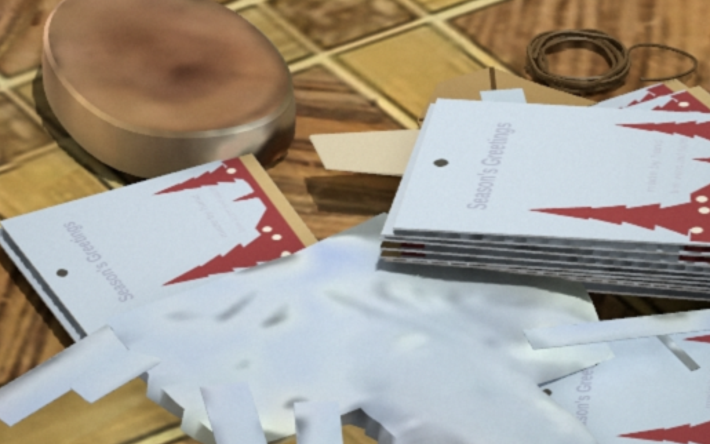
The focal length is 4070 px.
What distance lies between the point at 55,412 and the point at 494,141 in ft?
0.497

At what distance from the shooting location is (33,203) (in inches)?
45.95

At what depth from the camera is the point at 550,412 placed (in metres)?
1.071

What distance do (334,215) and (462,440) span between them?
0.434 ft

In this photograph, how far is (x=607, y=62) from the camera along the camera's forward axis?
1232 mm

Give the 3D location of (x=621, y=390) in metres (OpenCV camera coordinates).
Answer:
(0.071, 0.045, 1.088)

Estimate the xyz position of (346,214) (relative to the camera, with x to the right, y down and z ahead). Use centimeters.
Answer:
(-0.2, -0.2, 116.6)

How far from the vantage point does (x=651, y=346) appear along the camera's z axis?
1.104m

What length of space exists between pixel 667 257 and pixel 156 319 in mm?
140

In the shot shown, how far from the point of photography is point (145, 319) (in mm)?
1105

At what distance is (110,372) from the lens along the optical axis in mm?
1090

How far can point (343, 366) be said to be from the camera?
3.560 ft

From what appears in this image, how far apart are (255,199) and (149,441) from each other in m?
0.104

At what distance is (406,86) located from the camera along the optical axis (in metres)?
1.220

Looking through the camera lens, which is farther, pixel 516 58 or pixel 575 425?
pixel 516 58

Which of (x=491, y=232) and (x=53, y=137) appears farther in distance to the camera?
(x=53, y=137)

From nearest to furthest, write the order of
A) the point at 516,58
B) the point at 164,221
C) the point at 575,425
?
1. the point at 575,425
2. the point at 164,221
3. the point at 516,58

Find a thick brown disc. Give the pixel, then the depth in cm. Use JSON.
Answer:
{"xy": [141, 101], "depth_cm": 117.9}
